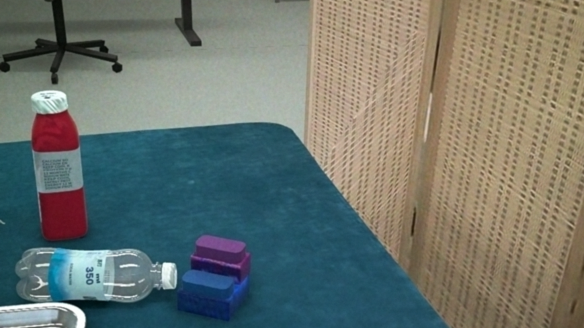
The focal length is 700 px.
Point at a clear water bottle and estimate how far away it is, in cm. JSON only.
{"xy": [130, 271], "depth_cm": 76.6}
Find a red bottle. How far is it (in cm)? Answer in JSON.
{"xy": [60, 174], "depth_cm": 86.4}
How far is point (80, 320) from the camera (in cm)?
73.7
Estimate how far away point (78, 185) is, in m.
0.88
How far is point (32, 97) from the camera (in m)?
0.84
